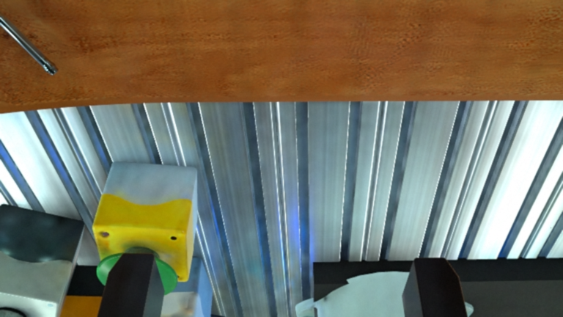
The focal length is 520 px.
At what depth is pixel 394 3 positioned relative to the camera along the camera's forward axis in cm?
31.9

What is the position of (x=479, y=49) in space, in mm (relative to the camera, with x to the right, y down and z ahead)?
(130, -72, 343)

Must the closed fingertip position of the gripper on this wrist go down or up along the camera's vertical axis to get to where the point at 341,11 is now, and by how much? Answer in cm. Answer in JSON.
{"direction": "up", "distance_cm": 11.9}

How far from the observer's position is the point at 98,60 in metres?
0.35

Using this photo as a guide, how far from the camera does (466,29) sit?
0.33 meters

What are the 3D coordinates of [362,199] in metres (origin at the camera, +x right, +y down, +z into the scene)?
(0.072, 0.037, 0.460)

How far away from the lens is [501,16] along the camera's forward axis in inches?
12.82

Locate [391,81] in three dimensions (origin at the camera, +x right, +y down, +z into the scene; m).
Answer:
(0.076, -0.053, 0.363)

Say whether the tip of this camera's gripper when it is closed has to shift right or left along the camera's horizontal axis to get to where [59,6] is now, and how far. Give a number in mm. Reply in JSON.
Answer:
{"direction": "left", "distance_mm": 138}

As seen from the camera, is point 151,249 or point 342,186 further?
point 342,186

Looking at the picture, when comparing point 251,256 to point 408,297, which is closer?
point 408,297

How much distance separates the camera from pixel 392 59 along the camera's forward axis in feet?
1.15

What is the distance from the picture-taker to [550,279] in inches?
20.13

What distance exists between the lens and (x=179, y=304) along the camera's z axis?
49.2 cm

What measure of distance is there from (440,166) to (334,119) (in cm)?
10.5

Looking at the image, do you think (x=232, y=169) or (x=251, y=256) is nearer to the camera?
(x=232, y=169)

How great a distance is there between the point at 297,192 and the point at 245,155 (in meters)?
0.06

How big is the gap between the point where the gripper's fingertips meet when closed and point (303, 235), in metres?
0.40

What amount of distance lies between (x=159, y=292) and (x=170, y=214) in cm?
27.6

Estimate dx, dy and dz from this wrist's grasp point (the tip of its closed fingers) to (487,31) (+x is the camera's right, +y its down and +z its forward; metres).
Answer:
(0.131, -0.109, 0.212)

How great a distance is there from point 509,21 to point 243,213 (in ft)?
0.88

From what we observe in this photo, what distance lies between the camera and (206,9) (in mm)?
322

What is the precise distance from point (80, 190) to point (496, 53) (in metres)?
0.35

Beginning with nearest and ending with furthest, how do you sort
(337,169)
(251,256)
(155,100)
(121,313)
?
(121,313) → (155,100) → (337,169) → (251,256)

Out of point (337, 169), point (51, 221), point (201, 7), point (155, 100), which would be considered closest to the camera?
point (201, 7)

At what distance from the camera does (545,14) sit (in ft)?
1.06

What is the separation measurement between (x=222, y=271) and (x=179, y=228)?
17.8 centimetres
